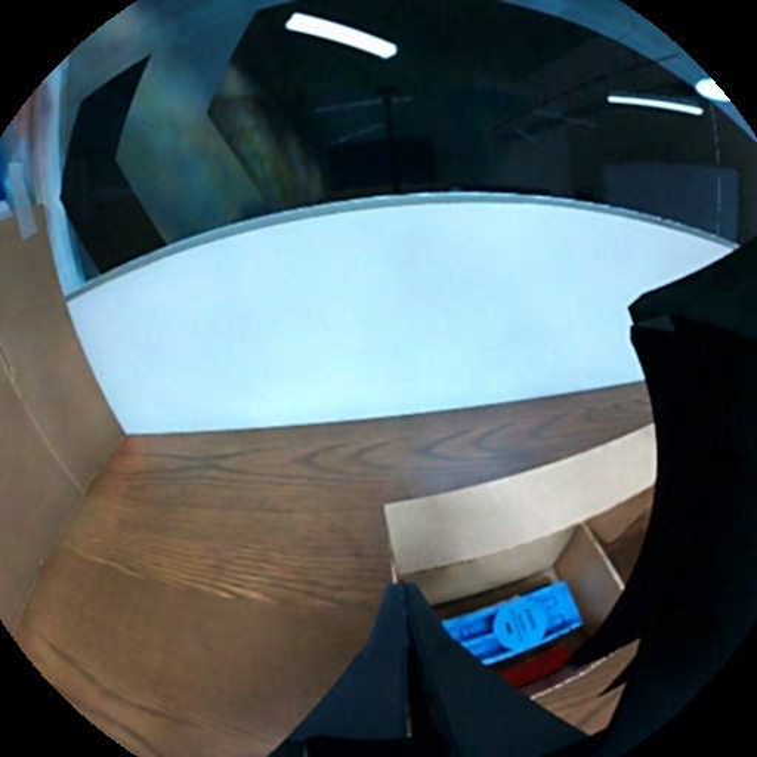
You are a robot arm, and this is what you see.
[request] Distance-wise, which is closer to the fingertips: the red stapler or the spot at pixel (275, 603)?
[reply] The red stapler.
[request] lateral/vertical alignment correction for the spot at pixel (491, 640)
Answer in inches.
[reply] Right: 4 inches / down: 7 inches.
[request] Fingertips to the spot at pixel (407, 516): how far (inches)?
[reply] 2 inches.
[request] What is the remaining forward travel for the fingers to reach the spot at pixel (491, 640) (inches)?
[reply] 3 inches.
